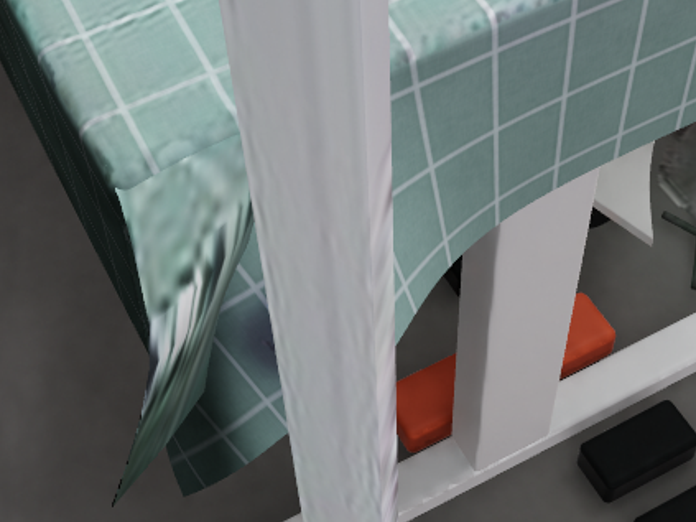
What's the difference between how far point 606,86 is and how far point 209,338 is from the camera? 8.4 cm.
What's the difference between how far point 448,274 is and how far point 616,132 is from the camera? 66.3 cm.
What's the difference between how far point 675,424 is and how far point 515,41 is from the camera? 62.9 cm.
